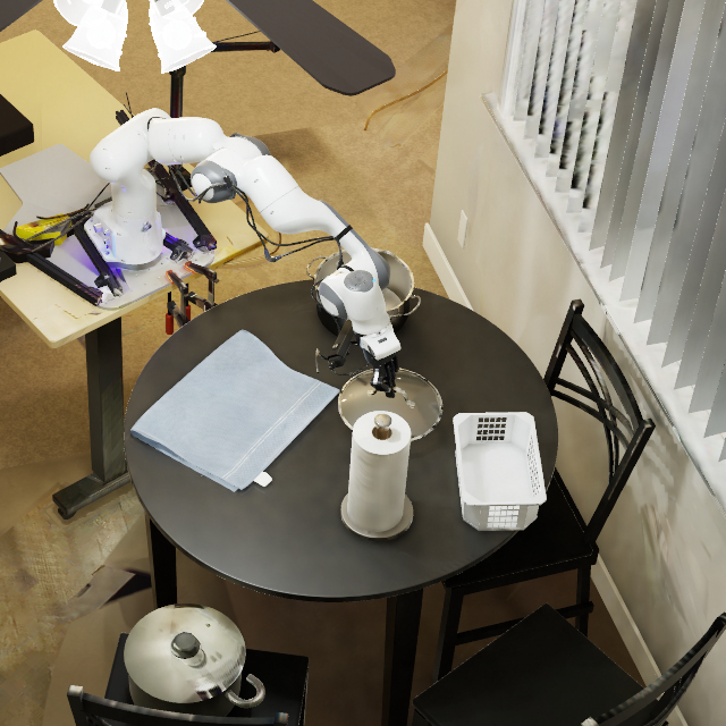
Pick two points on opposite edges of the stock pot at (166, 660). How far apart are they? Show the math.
True size ≈ 26.9 cm
Edges: (124, 660), (244, 660)
Size in pixels = 244 - 124 = 120 px
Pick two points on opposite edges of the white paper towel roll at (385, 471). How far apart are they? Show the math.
True size ≈ 12.7 cm
Edges: (350, 469), (407, 473)
Size in pixels = √((407 - 350)² + (473 - 469)²) = 57 px
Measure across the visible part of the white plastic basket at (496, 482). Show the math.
True size ≈ 19.5 cm
Edges: (458, 474), (541, 465)
Size in pixels = √((541 - 458)² + (474 - 465)²) = 83 px
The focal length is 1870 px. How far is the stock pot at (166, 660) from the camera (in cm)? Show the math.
Distance = focal length × true size / size in pixels = 1870 × 26.9 / 120 = 419.2 cm
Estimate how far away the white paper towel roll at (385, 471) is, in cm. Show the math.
Distance = focal length × true size / size in pixels = 1870 × 12.7 / 57 = 416.6 cm
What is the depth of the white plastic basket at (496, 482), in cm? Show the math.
Distance = focal length × true size / size in pixels = 1870 × 19.5 / 83 = 439.3 cm
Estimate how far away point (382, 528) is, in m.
4.279
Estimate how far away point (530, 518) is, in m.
4.320
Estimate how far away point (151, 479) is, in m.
4.394
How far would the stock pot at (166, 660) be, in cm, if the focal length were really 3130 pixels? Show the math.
Distance = focal length × true size / size in pixels = 3130 × 26.9 / 120 = 701.6 cm
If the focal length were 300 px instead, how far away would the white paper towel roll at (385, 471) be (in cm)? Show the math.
Distance = focal length × true size / size in pixels = 300 × 12.7 / 57 = 66.8 cm
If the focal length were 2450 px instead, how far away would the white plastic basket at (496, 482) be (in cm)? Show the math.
Distance = focal length × true size / size in pixels = 2450 × 19.5 / 83 = 575.6 cm
